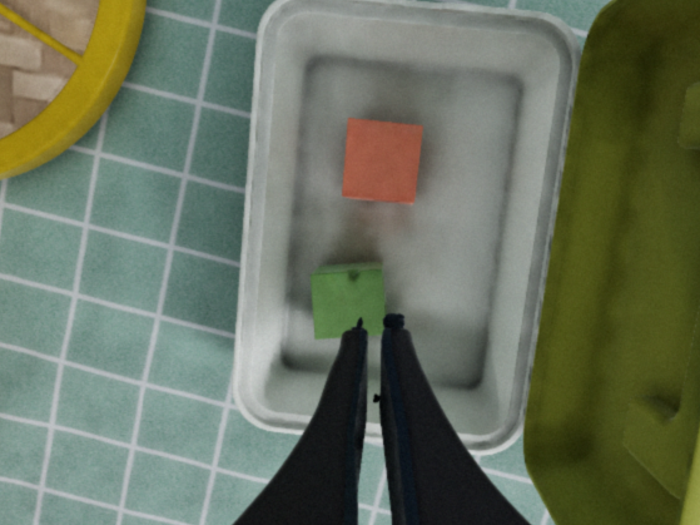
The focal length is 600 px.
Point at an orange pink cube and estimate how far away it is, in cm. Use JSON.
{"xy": [386, 161], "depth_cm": 27.0}
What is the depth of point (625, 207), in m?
0.232
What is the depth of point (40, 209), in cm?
31.9
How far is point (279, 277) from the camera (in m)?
0.299
